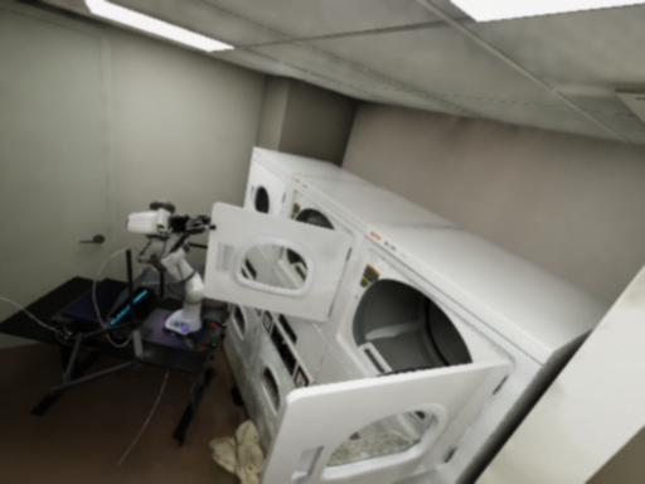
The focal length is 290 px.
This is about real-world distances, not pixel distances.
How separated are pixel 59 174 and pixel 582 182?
3.103 metres

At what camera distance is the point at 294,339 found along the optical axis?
5.455ft

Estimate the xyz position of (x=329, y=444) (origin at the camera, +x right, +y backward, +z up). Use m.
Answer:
(0.014, -0.589, -0.409)

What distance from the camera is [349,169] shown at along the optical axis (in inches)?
101.37

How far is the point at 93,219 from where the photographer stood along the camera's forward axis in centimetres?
229.0

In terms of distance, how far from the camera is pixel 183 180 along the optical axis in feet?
8.215

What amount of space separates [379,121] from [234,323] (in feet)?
6.708

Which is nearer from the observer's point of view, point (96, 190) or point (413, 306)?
point (413, 306)

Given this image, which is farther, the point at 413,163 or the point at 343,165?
the point at 343,165

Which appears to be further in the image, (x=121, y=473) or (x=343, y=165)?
(x=343, y=165)

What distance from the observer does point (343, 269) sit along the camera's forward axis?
1277mm

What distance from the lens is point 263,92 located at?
2485 millimetres

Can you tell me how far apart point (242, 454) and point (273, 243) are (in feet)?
5.457

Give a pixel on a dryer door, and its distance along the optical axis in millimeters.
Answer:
(335, 441), 592 millimeters

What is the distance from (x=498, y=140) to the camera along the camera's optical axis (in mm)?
1550

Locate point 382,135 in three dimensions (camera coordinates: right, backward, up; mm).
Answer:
(461, -2241, 820)

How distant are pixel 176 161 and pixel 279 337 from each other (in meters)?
1.674

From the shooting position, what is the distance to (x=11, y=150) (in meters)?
1.884
